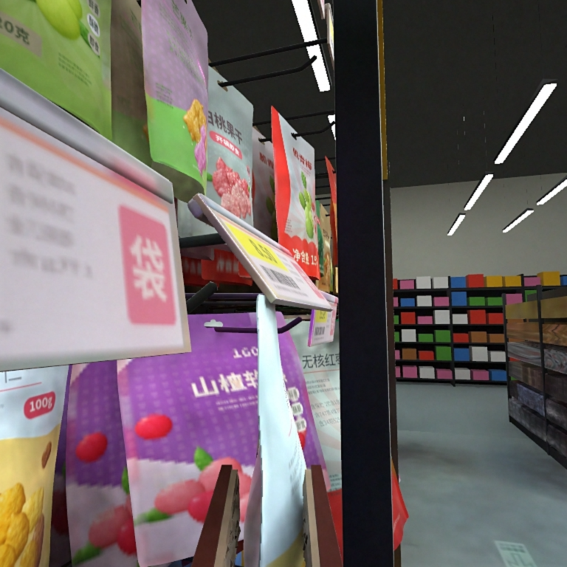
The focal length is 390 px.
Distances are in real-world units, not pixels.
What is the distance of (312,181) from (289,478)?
624 millimetres

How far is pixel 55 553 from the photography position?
1.066 ft

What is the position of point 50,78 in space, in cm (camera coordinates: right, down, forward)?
(-13.3, -11.7, 22.4)

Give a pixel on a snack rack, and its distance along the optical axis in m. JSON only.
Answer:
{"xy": [359, 220], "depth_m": 0.258}

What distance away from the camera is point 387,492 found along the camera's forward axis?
0.24 meters

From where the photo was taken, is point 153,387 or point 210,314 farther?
point 210,314

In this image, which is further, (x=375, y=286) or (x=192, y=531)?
(x=192, y=531)

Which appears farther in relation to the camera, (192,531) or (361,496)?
(192,531)

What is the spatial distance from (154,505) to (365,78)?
33.4cm

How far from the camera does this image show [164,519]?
279 millimetres

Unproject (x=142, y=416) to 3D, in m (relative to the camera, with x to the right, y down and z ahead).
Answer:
(-0.109, 0.102, 0.301)

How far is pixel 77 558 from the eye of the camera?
0.28m

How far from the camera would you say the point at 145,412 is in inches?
11.92

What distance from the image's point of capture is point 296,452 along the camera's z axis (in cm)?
14.2

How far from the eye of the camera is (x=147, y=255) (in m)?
0.09

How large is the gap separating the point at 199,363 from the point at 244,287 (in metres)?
0.65

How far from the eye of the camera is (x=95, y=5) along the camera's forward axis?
275 mm

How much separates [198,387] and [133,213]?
27.6 centimetres
